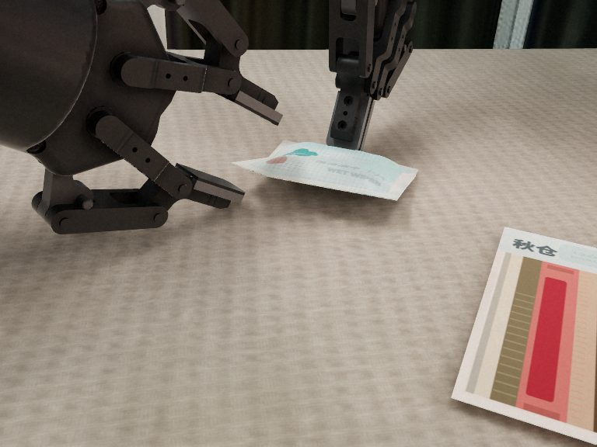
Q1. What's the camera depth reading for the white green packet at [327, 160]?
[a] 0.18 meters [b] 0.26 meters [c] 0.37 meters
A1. c

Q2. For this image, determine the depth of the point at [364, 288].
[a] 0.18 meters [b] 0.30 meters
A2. b

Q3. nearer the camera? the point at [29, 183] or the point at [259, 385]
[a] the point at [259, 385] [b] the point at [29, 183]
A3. a

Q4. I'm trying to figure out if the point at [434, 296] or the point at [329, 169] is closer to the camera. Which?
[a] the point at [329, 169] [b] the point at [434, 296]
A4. b

